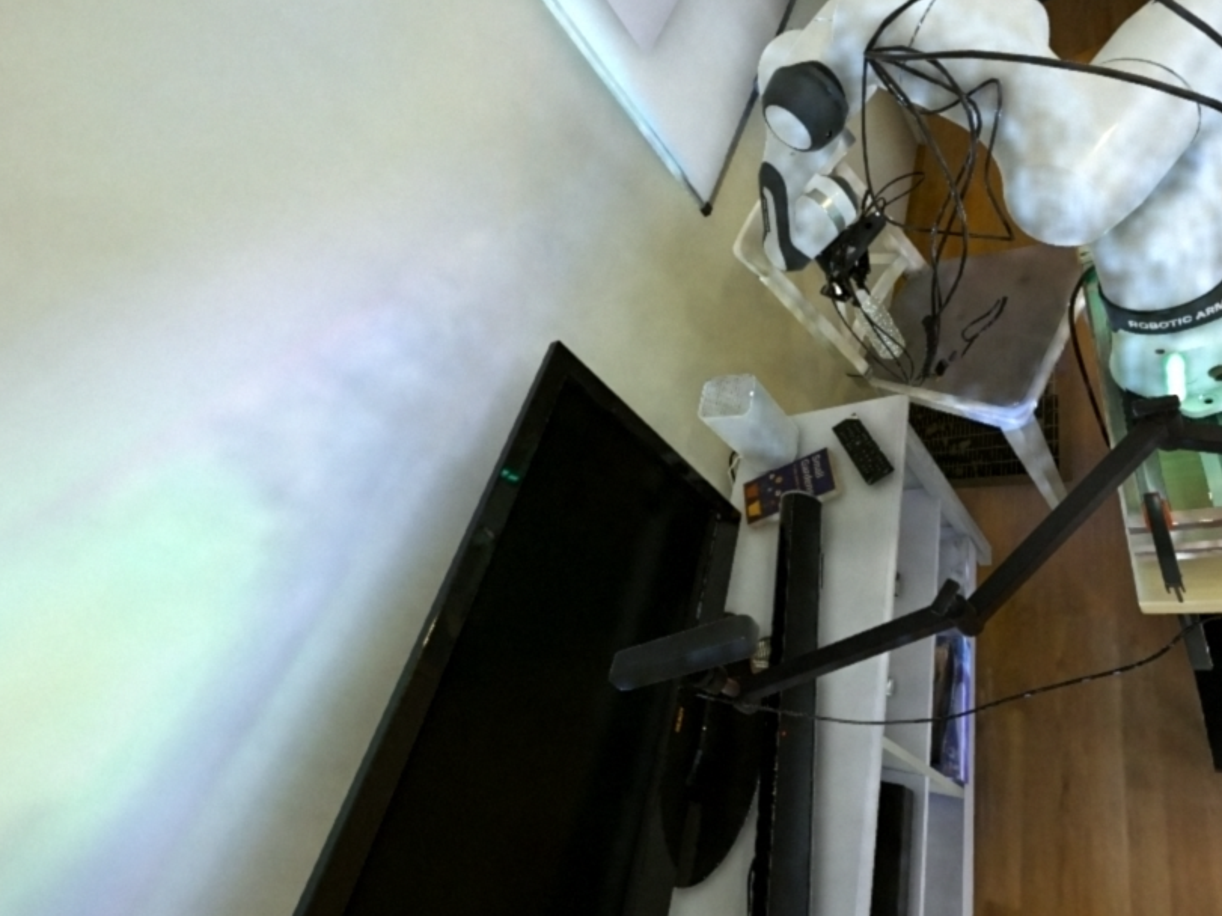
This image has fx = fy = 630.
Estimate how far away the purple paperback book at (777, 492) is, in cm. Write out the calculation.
Physical size ≈ 19.5 cm
Edge pixels: (744, 506), (836, 470)
Size in the image = √((836 - 744)² + (506 - 470)²) = 99 px
Depth = focal length × physical size / size in the image = 630 × 19.5 / 99 = 124.1 cm
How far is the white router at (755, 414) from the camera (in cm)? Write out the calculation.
Physical size ≈ 12.5 cm
Edge pixels: (727, 443), (772, 398)
Size in the image = √((772 - 727)² + (443 - 398)²) = 64 px
Depth = focal length × physical size / size in the image = 630 × 12.5 / 64 = 123.0 cm
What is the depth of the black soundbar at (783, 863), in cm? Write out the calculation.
Physical size ≈ 7.6 cm
Edge pixels: (753, 862), (812, 864)
Size in the image = √((812 - 753)² + (864 - 862)²) = 59 px
Depth = focal length × physical size / size in the image = 630 × 7.6 / 59 = 81.2 cm
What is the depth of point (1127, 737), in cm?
121.9
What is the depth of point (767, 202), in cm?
100.7
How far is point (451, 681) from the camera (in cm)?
69.0
